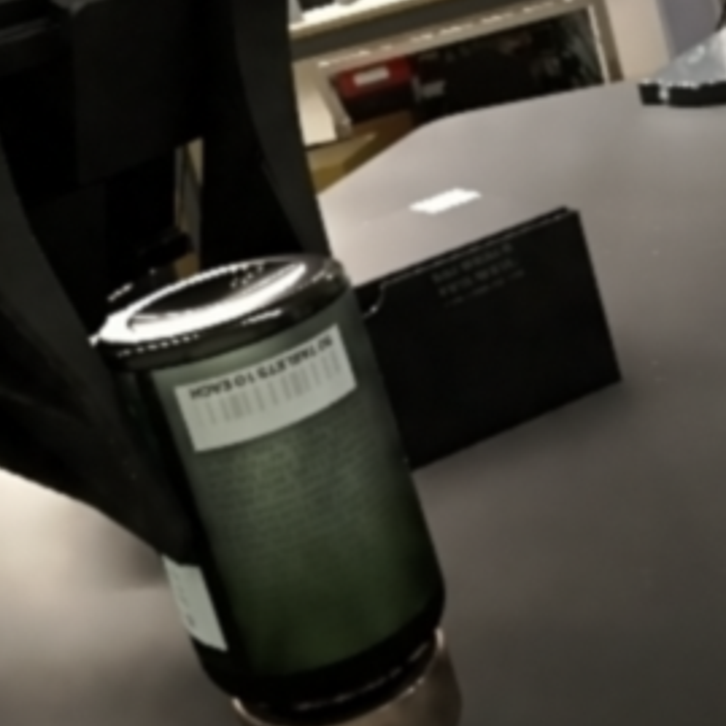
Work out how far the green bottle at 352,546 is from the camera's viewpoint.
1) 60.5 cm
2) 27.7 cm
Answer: 2
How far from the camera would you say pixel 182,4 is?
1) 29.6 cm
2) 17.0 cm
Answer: 1
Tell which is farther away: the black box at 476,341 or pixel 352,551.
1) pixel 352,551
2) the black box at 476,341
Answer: 2
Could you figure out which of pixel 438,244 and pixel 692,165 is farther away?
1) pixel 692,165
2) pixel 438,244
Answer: 1
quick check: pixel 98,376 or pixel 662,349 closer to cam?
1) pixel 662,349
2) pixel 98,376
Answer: 2
